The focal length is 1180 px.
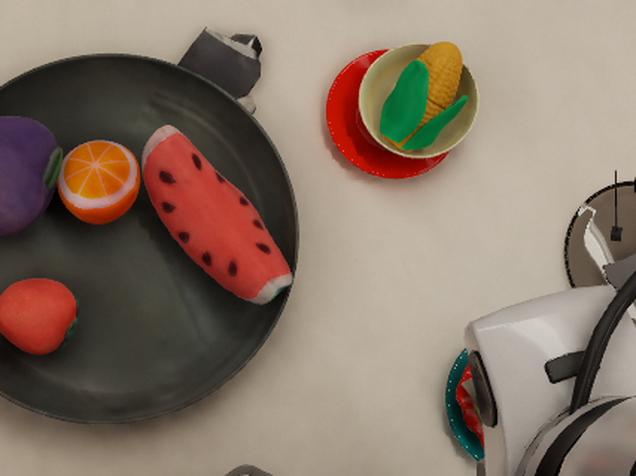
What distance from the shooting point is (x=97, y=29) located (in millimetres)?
836

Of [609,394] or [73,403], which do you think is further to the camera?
[73,403]

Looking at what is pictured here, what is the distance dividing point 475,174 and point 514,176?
0.028 metres

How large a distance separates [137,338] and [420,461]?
207 mm

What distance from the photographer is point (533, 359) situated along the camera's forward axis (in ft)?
1.515

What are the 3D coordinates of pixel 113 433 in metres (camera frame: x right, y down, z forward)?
(-0.135, 0.130, 0.777)

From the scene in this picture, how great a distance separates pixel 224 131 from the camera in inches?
32.08

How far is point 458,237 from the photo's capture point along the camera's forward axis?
0.829 m

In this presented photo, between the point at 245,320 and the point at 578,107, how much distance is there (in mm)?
290

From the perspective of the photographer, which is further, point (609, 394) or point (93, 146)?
point (93, 146)

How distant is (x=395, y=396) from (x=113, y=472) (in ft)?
0.638

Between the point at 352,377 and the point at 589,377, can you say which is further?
the point at 352,377

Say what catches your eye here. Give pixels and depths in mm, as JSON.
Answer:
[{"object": "halved orange", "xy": [96, 189], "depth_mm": 761}, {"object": "watermelon slice", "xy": [186, 200], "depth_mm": 759}, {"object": "red strawberry", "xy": [35, 308], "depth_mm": 735}, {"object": "yellow corn", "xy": [438, 79], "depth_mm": 791}]

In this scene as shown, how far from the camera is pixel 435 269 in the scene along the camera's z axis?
0.823 meters

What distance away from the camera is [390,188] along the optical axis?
32.76 inches

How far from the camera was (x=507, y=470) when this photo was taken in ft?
1.464

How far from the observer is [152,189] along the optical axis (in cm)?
77.1

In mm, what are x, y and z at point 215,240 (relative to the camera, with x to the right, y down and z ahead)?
(-66, 1, 757)
